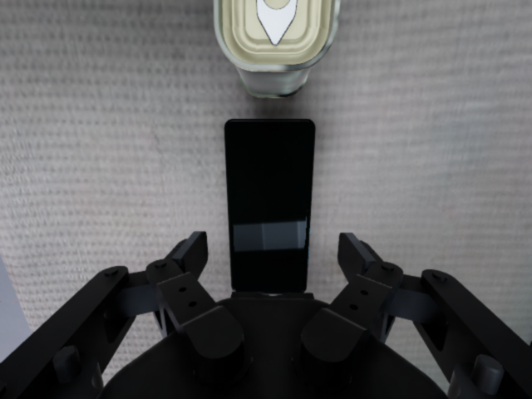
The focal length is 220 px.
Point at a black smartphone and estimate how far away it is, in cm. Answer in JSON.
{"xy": [268, 165], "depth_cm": 18.7}
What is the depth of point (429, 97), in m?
0.199
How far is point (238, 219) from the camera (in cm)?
20.0
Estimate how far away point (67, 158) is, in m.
0.219
